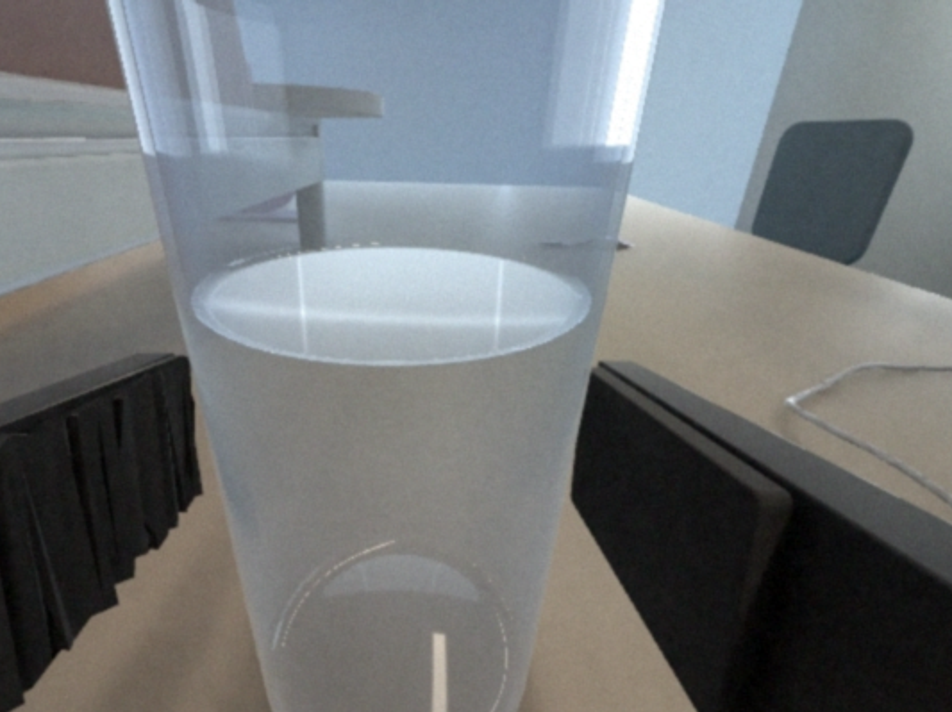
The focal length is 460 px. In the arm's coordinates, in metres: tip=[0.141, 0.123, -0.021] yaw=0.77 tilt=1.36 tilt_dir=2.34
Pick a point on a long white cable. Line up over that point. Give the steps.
Long white cable: at (938, 489)
Going straight down, the gripper lands at: (390, 658)
Error right in the image ≈ 0.192 m
Error up in the image ≈ 0.055 m
Image right, in the arm's axes = (cos(yaw), sin(yaw)) = (cos(0.77), sin(0.77)) = (0.718, 0.696)
Image up, in the arm's axes = (-sin(yaw), cos(yaw)) = (-0.696, 0.718)
Move = error right × image right + error up × image up = 0.192 × (0.718, 0.696) + 0.055 × (-0.696, 0.718) = (0.100, 0.173) m
New position = tip + move = (0.141, 0.123) + (0.100, 0.173) = (0.241, 0.296) m
Length of the move = √(0.100² + 0.173²) = 0.200 m
Lined up before the move (within 0.02 m)? 0.200 ≥ 0.02, so no
